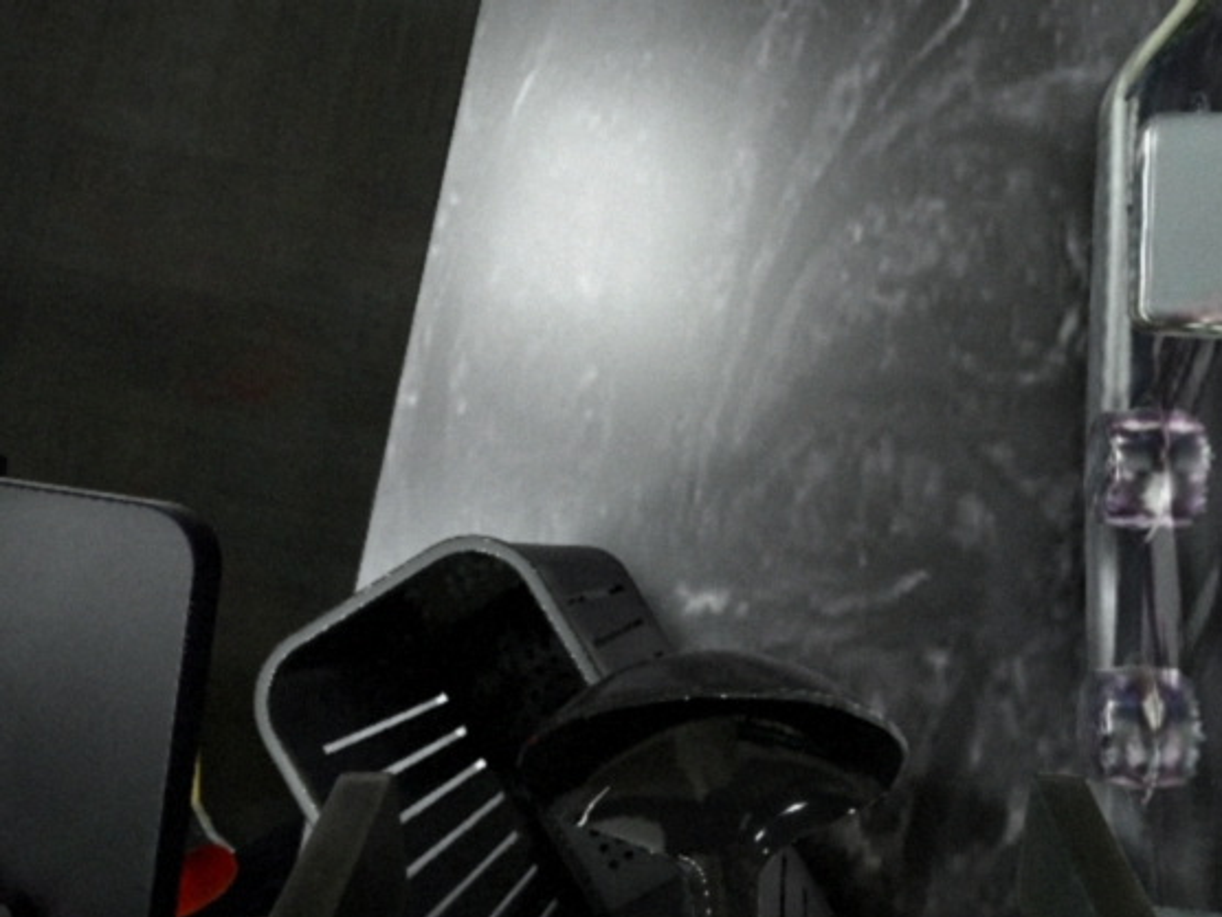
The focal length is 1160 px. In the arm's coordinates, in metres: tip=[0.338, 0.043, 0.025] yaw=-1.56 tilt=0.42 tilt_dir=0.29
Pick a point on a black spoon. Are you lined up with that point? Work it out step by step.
Black spoon: at (781, 746)
Going straight down, the gripper lands at: (725, 742)
Offset right in the picture ≈ 0.010 m
Offset up in the picture ≈ 0.000 m
Picture right, in the arm's axes = (cos(yaw), sin(yaw)) = (cos(-1.56), sin(-1.56)) = (0.011, -1.000)
Picture up, in the arm's axes = (-sin(yaw), cos(yaw)) = (1.000, 0.011)
Move = offset right × picture right + offset up × picture up = 0.010 × (0.011, -1.000) + 0.000 × (1.000, 0.011) = (0.000, -0.010) m
Target = tip + move = (0.338, 0.043) + (0.000, -0.010) = (0.338, 0.033) m
Length of the move = √(0.000² + (-0.010)²) = 0.010 m
Lined up (within 0.02 m)? 0.010 < 0.02, so yes
